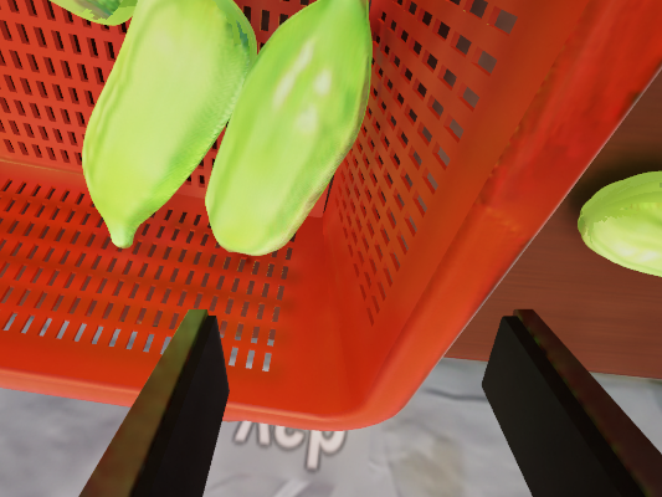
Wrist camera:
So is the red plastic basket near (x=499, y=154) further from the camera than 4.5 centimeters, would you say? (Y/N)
Y
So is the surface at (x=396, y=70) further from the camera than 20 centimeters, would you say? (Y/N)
N
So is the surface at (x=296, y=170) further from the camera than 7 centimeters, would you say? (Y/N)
Y
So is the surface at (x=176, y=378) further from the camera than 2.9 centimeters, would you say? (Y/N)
Y
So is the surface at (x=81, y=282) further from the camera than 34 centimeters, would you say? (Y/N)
N
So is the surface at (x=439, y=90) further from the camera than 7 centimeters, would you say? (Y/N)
Y
